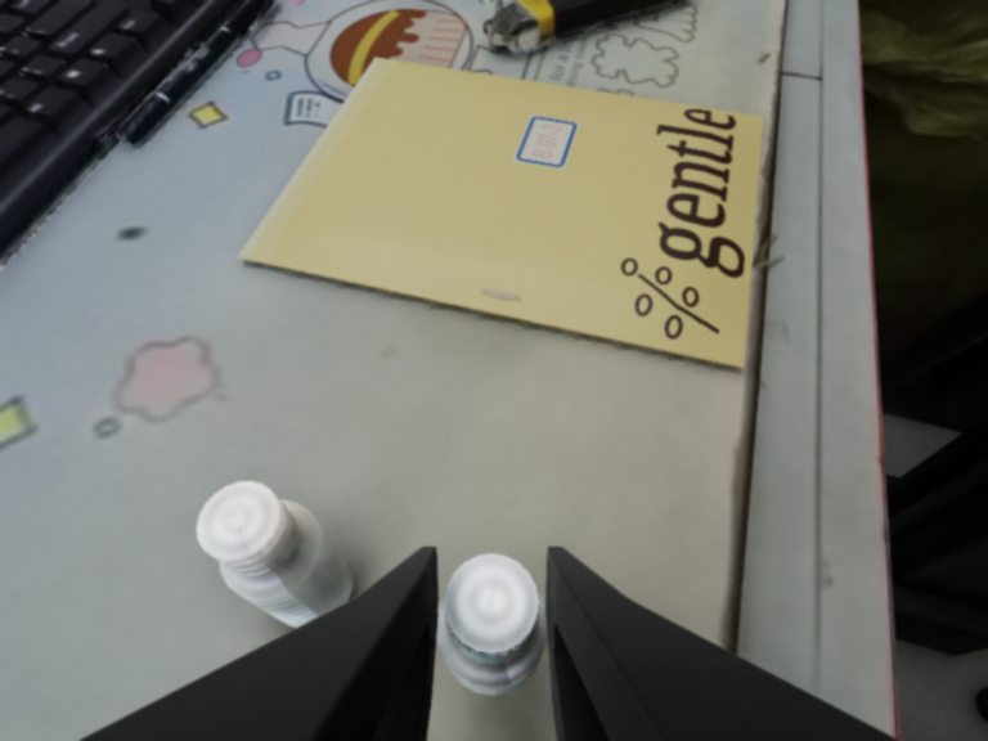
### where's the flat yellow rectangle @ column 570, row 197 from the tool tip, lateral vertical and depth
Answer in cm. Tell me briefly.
3.2cm right, 6.6cm up and 16.3cm forward.

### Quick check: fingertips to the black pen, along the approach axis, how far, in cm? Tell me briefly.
The black pen is 23.6cm ahead.

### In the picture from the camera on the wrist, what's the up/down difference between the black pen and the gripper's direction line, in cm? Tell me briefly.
Should be 12.4cm up.

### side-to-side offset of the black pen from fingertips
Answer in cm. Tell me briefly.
From here, 15.5cm left.

